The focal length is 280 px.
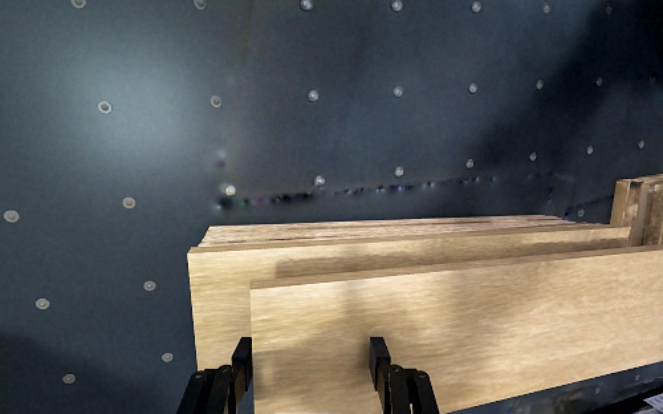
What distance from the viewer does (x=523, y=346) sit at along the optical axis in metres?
0.18

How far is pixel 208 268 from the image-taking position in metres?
0.17

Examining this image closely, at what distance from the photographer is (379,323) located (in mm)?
150

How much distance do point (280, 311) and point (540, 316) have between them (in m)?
0.17

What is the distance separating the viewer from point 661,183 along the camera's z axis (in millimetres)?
344

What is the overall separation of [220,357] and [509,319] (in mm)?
189

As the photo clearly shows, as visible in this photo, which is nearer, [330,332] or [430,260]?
[330,332]

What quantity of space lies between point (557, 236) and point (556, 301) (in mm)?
85

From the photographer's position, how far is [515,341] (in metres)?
0.18

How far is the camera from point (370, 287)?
147 mm

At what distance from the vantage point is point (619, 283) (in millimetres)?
203

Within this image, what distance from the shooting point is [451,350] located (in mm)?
166

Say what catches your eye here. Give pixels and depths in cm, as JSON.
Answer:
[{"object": "drilled light wood panel", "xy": [633, 210], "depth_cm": 36.5}]

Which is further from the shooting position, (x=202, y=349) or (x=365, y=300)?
(x=202, y=349)

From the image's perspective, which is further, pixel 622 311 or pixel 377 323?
pixel 622 311

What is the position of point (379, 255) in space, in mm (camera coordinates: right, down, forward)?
(33, 36, 205)

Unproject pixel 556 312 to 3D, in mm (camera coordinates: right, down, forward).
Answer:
(144, 70, 188)

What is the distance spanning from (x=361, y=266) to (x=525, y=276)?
0.331 feet
